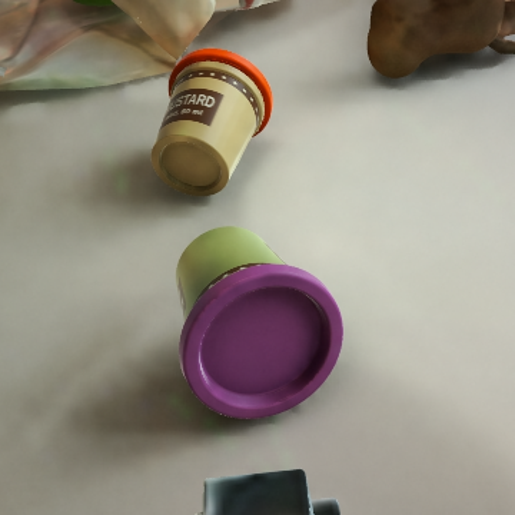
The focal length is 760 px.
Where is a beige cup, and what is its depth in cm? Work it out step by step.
Location: (199, 155)
Edge pixels: (174, 189), (234, 68)
Span in pixels = sqrt((234 - 174)**2 + (189 - 68)**2) = 135 px
Actual span ~ 6.3 cm
Depth = focal length * actual span / span in pixels = 760 * 6.3 / 135 = 35.5 cm
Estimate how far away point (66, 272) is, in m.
0.325
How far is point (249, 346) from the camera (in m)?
0.239
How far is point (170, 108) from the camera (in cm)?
34.9
